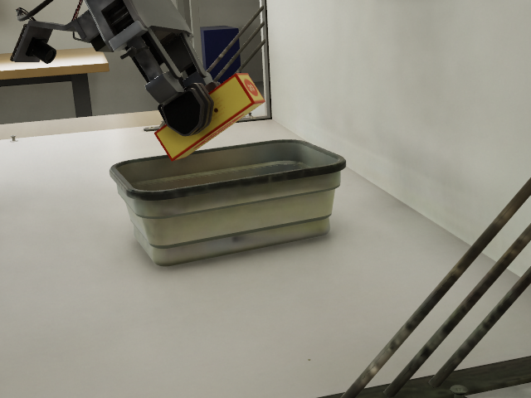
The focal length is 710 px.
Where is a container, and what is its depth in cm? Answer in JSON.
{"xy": [271, 201], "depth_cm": 52.4}
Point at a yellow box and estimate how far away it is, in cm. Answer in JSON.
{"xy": [233, 92], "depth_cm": 51.7}
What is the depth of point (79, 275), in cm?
50.6
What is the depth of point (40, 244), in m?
0.574
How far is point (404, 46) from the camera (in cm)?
59.2
